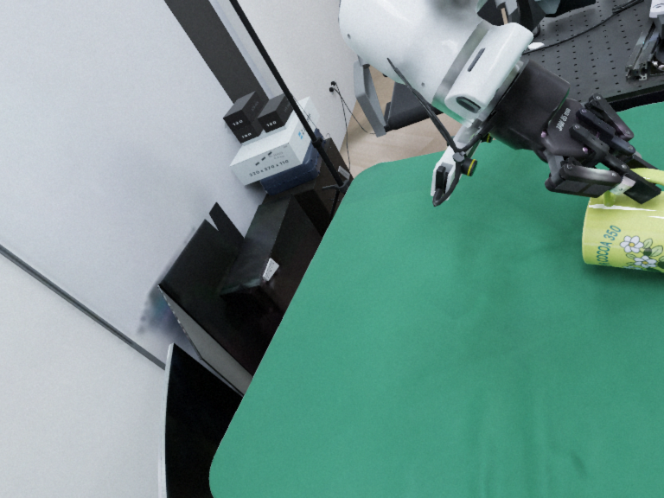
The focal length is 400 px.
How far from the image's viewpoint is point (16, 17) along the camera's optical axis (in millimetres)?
1148

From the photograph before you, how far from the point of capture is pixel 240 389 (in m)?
1.054

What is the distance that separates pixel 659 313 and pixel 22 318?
125.6 centimetres

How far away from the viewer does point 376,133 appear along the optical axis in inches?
71.08

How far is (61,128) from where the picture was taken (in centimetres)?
119.3

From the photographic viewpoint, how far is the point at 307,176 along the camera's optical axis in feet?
5.865

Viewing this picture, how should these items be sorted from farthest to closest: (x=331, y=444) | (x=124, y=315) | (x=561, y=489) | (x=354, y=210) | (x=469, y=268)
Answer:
(x=124, y=315), (x=354, y=210), (x=469, y=268), (x=331, y=444), (x=561, y=489)

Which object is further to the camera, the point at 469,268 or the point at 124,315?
the point at 124,315

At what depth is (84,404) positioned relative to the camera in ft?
3.576

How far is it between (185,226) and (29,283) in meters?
0.558

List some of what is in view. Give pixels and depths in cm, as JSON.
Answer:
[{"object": "yellow cup", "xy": [630, 229], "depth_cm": 39.2}]

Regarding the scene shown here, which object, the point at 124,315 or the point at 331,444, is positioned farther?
the point at 124,315

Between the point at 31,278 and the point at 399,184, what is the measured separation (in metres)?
0.950

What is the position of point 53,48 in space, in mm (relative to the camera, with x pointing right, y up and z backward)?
(-826, 595, -1221)

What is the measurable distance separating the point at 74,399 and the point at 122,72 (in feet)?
3.502

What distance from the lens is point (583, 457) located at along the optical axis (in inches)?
13.95

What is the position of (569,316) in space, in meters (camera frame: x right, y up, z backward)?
(0.271, -0.077, -0.448)

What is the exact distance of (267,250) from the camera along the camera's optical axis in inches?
59.30
